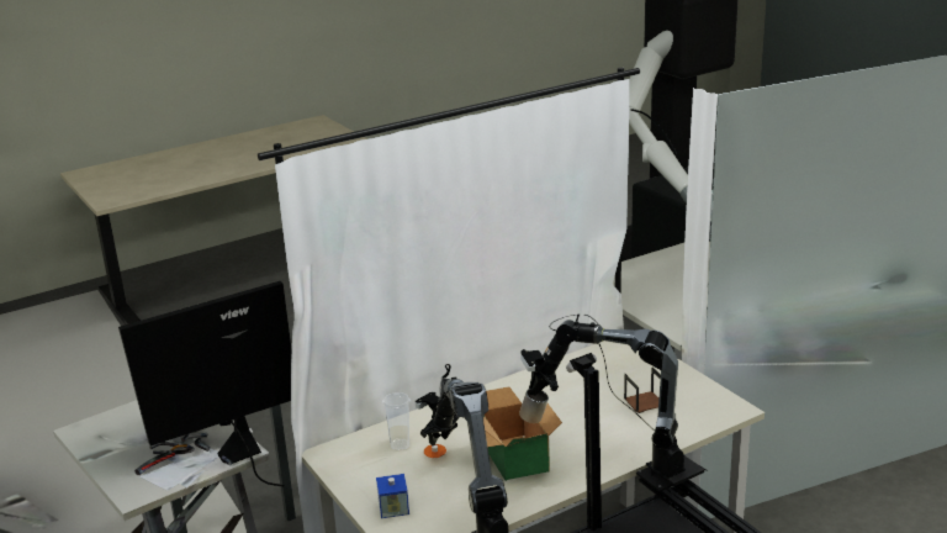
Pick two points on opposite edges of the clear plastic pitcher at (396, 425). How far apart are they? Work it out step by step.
Real span ≈ 18.0 cm
Opposite edges: (396, 392), (396, 448)
Apparent span = 448 − 392 = 56 px
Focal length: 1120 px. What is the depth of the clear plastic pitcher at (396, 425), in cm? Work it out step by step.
Distance from the camera = focal length × real span ÷ apparent span = 1120 × 18.0 ÷ 56 = 360.0 cm
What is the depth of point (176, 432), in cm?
351.3
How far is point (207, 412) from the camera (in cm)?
354.3
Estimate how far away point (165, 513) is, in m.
4.544
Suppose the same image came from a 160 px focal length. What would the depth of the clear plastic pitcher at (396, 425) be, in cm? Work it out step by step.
Distance from the camera = focal length × real span ÷ apparent span = 160 × 18.0 ÷ 56 = 51.4 cm
